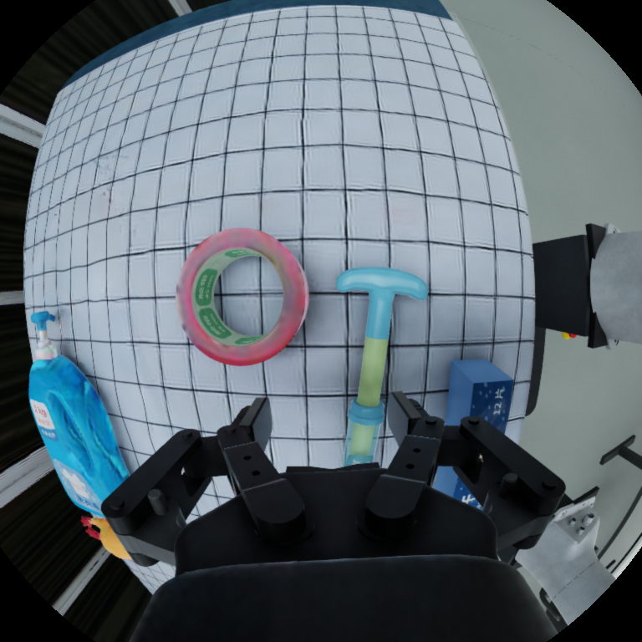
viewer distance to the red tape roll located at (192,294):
0.20 m.
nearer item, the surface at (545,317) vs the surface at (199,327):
The surface at (199,327).
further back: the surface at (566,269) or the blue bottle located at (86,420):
The surface at (566,269).
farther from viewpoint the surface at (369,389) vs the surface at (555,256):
The surface at (555,256).
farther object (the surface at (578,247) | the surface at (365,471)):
The surface at (578,247).
